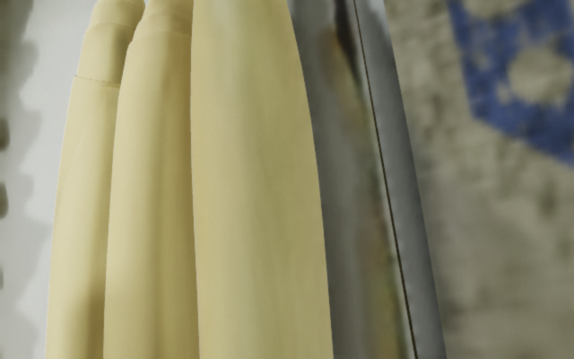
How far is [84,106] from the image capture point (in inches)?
5.92

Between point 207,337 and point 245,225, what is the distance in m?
0.028

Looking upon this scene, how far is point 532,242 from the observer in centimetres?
11.1

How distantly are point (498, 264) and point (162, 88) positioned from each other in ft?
0.332

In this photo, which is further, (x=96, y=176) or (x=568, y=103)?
(x=96, y=176)

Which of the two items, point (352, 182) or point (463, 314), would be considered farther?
point (352, 182)

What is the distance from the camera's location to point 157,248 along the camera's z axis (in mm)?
125

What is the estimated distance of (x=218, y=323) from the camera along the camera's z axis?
0.355ft

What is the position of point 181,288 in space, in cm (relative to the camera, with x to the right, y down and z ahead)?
(-2.8, 2.9, 12.5)

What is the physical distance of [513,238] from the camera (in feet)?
0.372

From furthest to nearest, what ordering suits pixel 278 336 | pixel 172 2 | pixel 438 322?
pixel 172 2 → pixel 438 322 → pixel 278 336

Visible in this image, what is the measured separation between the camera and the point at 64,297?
0.459 feet

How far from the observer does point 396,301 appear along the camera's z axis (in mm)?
132

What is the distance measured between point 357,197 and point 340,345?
0.044 m

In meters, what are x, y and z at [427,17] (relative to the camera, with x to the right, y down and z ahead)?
(0.039, -0.045, 0.130)

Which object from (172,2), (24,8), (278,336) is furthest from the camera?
(24,8)

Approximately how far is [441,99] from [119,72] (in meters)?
0.101

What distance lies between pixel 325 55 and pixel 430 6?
36mm

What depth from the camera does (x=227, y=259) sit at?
4.29 inches

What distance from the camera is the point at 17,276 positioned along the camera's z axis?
0.224 m

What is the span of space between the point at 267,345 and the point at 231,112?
0.179ft

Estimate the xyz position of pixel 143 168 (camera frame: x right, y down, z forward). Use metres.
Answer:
(-0.040, -0.003, 0.130)
